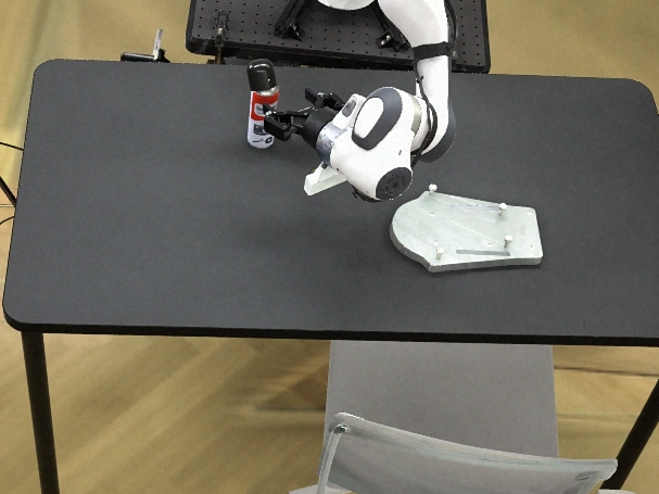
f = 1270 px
At full length, the metal plate at [461, 237] measures close to 0.29 m.
